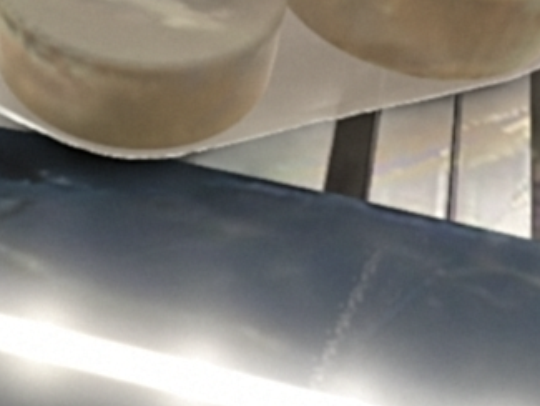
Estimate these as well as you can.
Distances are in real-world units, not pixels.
Q: distance from pixel (509,258) to pixel (401,262)?
A: about 0.021 meters
Q: Estimate the true distance between pixel (316,173) and pixel (248,155).
A: about 0.013 meters
Q: Identify whichever of pixel (401,262) and pixel (447,105) lies farther from the camera.
A: pixel (447,105)
Q: Please compute the straight-line distance between pixel (230,373) and pixel (512,340).
A: about 0.049 meters
Q: If I'm looking through this camera, how far away is pixel (509,258)?
A: about 0.153 meters
Q: Which is further into the scene, pixel (230,373) or pixel (248,155)?
A: pixel (248,155)
Q: In this picture, how far from the camera is pixel (512,340)?
A: about 0.142 meters
